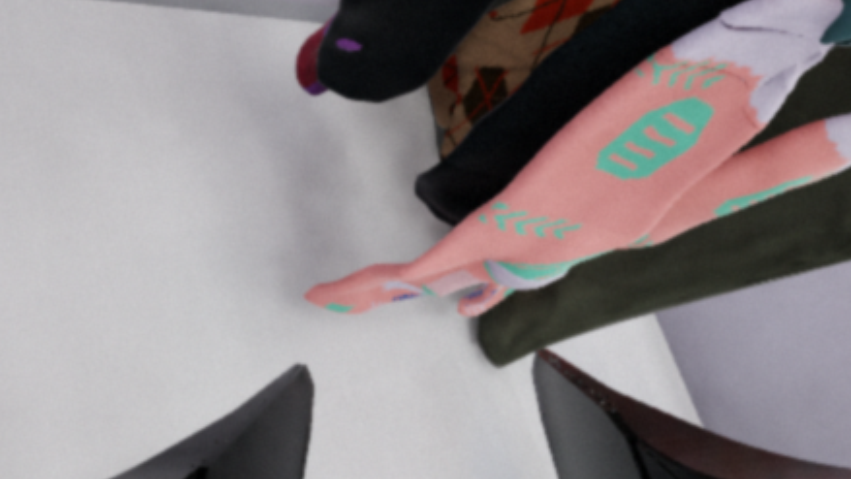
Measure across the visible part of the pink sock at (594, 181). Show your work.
Real size ≈ 28.3 cm
Edge pixels: (429, 294), (841, 13)
Apparent size = √((841 − 429)² + (294 − 13)²) = 499 px
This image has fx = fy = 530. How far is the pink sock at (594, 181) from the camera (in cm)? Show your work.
Depth = focal length × real size ÷ apparent size = 530 × 28.3 ÷ 499 = 30.1 cm
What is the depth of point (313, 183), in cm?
54.2
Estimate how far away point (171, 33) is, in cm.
50.7
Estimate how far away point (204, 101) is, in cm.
50.3
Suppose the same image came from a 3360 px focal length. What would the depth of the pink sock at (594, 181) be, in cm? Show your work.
Depth = focal length × real size ÷ apparent size = 3360 × 28.3 ÷ 499 = 190.6 cm
